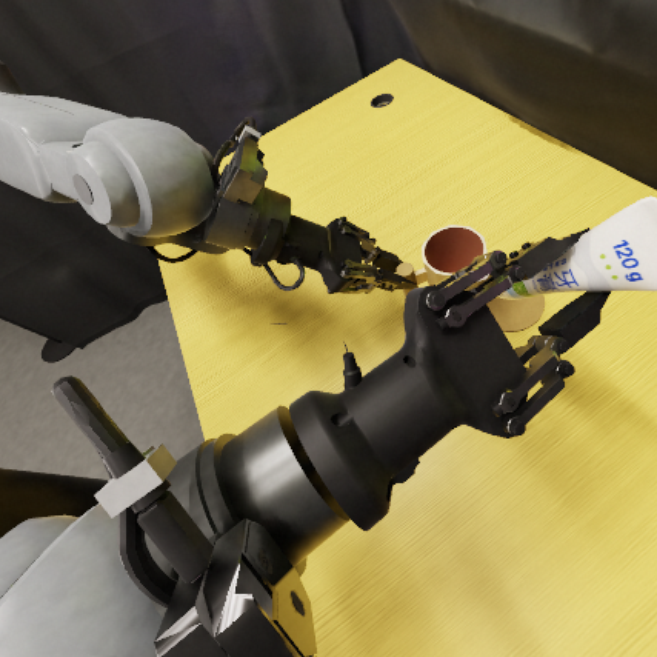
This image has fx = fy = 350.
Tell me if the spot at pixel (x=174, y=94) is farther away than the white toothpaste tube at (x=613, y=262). yep
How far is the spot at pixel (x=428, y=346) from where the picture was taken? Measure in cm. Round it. 17 centimetres
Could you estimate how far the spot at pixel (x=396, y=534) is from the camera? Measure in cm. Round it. 42 centimetres
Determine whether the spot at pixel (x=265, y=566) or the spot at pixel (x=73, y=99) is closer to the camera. the spot at pixel (x=265, y=566)
